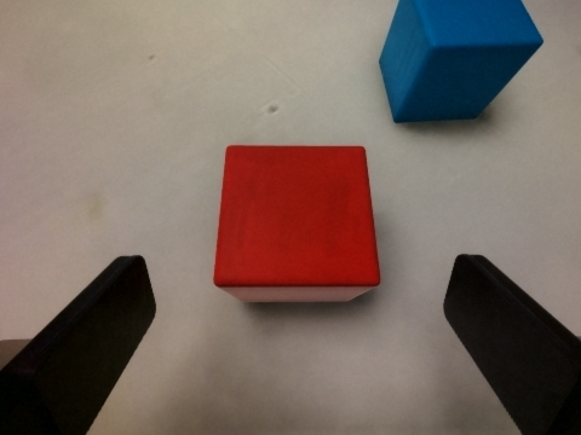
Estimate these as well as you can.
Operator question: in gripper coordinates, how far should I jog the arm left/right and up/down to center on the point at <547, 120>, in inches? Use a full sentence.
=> It's 5.9in to the right and 1.4in up in the gripper's frame.
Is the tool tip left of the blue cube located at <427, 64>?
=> yes
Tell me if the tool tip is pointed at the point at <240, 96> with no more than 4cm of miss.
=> no
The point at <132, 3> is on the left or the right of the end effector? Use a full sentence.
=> The side of the gripper that the point at <132, 3> is on is the left.
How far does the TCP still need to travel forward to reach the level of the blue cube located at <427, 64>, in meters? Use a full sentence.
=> To be level with the blue cube located at <427, 64>, the gripper must still advance 0.064m.
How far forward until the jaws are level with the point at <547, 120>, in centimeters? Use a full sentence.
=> The forward offset of the point at <547, 120> from the gripper's fingertips along the gripper's axis is 9.7cm.
